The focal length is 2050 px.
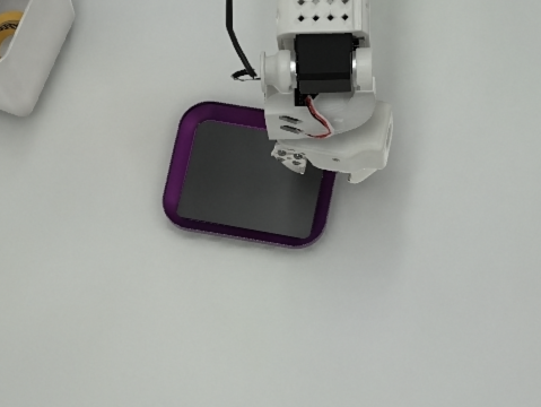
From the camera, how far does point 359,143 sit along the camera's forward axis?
1204 mm

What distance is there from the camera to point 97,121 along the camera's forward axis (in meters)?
1.35

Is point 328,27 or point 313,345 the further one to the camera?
point 313,345

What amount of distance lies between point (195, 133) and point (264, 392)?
0.585 feet

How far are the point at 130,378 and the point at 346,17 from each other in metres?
0.29

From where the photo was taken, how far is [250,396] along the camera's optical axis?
1.28 metres

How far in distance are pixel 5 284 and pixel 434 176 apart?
0.930 ft

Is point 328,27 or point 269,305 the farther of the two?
point 269,305

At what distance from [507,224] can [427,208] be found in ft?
0.17

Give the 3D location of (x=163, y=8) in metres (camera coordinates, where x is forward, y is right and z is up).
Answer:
(1.370, -0.072, 0.130)

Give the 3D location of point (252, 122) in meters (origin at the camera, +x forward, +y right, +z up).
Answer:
(1.336, -0.012, 0.052)

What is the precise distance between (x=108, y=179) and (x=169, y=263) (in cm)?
7.1

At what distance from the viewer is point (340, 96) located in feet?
3.83

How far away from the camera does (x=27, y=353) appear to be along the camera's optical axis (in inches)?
51.20

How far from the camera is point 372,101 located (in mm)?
1170

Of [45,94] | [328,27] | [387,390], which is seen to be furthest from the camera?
[45,94]

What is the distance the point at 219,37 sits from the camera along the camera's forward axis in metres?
1.36

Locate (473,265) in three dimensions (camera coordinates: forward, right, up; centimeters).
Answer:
(129.5, 12.8, -3.9)

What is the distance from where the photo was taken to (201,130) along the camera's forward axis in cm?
133.6

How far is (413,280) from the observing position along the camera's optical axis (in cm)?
129.5

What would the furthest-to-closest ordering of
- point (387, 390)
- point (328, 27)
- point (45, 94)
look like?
point (45, 94), point (387, 390), point (328, 27)

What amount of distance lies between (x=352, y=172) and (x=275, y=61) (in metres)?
0.11

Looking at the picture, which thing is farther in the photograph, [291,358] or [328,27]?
[291,358]
